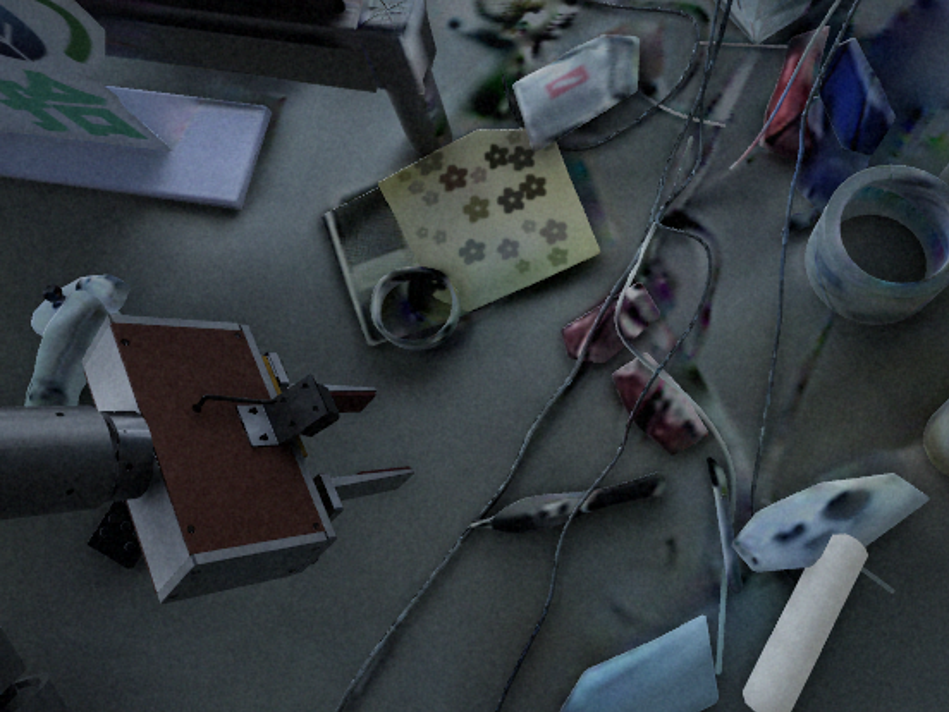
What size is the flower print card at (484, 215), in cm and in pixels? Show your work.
Actual span ≈ 13.7 cm
Opposite edges: (411, 249), (570, 177)
Span in pixels = √((570 - 411)² + (249 - 177)²) = 175 px
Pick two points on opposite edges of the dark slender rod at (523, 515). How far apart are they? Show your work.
Actual span ≈ 7.5 cm
Opposite edges: (471, 526), (575, 506)
Span in pixels = √((575 - 471)² + (526 - 506)²) = 106 px
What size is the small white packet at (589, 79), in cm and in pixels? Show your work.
Actual span ≈ 11.1 cm
Opposite edges: (522, 119), (639, 51)
Span in pixels = √((639 - 522)² + (119 - 51)²) = 135 px
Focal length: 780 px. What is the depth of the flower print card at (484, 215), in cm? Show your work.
Distance = focal length · actual span / span in pixels = 780 · 13.7 / 175 = 61.1 cm
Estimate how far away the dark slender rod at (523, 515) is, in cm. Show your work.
Distance = focal length · actual span / span in pixels = 780 · 7.5 / 106 = 55.2 cm
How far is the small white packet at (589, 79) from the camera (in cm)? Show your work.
Distance = focal length · actual span / span in pixels = 780 · 11.1 / 135 = 64.1 cm
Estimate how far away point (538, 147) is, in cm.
61.9
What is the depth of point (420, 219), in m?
0.616
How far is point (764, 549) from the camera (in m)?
0.519
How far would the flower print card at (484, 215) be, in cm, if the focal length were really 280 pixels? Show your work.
Distance = focal length · actual span / span in pixels = 280 · 13.7 / 175 = 21.9 cm
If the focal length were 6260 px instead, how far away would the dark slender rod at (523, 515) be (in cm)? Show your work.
Distance = focal length · actual span / span in pixels = 6260 · 7.5 / 106 = 442.9 cm
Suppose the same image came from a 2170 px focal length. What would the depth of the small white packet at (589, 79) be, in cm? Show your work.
Distance = focal length · actual span / span in pixels = 2170 · 11.1 / 135 = 178.4 cm
